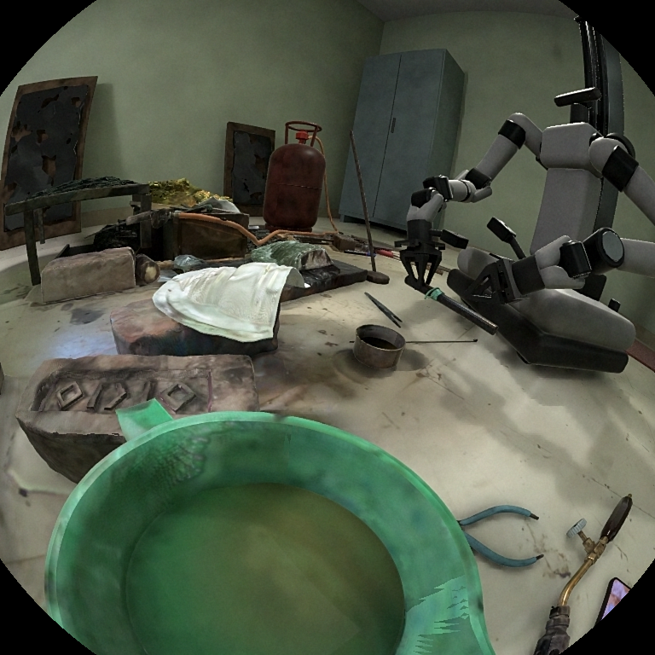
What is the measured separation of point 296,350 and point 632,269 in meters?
0.582

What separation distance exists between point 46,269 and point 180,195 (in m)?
0.869

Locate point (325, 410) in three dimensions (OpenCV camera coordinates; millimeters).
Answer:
(-3, 102, 329)

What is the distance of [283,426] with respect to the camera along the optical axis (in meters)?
0.115

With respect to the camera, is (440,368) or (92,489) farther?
(440,368)

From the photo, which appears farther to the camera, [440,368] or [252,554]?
[440,368]

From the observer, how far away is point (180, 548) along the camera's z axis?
8.5 cm

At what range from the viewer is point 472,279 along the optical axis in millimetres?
721

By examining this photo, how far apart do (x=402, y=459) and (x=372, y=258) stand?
70.4 centimetres

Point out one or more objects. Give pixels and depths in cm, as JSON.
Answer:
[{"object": "black tube", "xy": [492, 329], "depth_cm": 41.8}, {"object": "brick", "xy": [71, 282], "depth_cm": 43.8}, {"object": "white mold shell", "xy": [231, 300], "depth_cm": 31.5}, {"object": "small round pot", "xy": [378, 354], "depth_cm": 41.1}, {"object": "blue handled pliers", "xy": [489, 553], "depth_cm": 16.0}]

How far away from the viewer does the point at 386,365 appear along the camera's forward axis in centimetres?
42.2

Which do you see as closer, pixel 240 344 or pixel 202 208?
pixel 240 344

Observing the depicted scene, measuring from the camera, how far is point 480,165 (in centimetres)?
65.8

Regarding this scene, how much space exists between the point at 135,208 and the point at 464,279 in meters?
1.136

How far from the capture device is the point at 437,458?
277mm

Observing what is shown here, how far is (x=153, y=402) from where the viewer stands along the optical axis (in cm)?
11.6

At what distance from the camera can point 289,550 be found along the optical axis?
0.321 ft

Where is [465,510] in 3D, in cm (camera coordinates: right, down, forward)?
(14.0, 18.6, 21.3)
